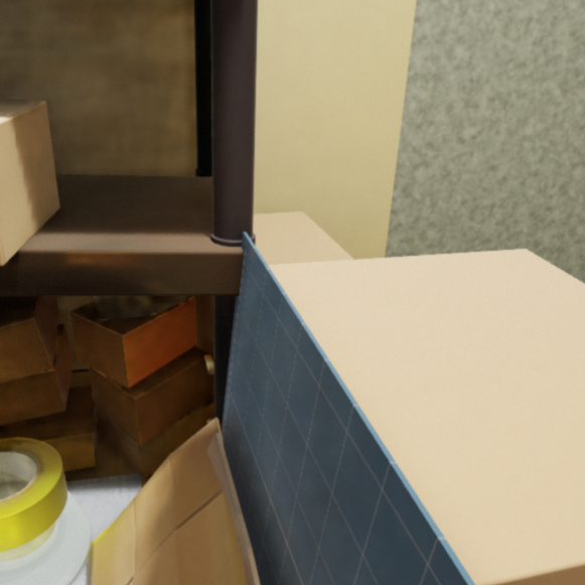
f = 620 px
[request] How far do you reckon point (4, 340) is from the yellow tape roll @ (48, 495)?
[reply] My estimate is 17.5 cm.
[request] Tell me the distance from the viewpoint to point (75, 198).
[reply] Estimated at 70.1 cm.
[request] Give the depth of the yellow tape roll @ (48, 495) relative to the camera.
[reply] It's roughly 60.0 cm from the lens.
[request] What is the depth value of point (373, 17)?
[reply] Roughly 83.3 cm.
[request] I'm trying to figure out if point (362, 530) or point (104, 571) is closer to the camera. Which?
[reply] Point (362, 530), by the look of it.
[request] Figure out whether point (4, 340) or point (260, 144) is nearer the camera.
[reply] Should be point (4, 340).
